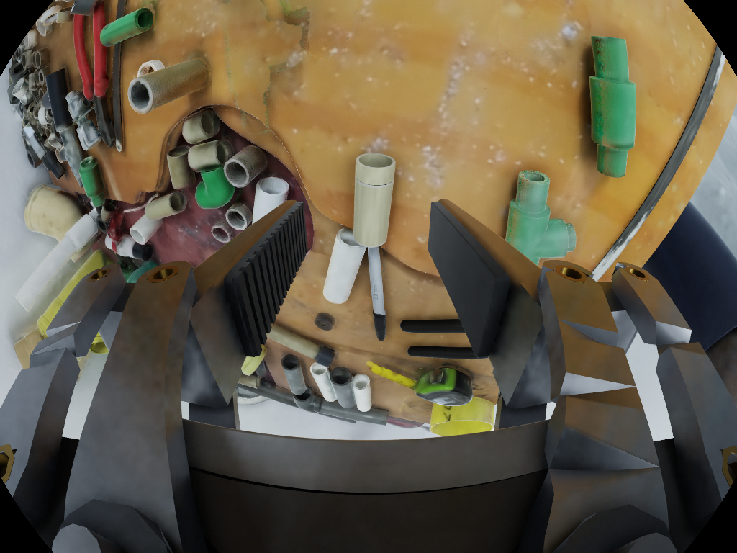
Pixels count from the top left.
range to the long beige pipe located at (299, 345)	14.5 inches
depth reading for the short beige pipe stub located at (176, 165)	7.9 inches
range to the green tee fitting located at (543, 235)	6.2 inches
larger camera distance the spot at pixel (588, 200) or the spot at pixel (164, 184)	the spot at pixel (164, 184)
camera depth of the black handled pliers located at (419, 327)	11.4 inches
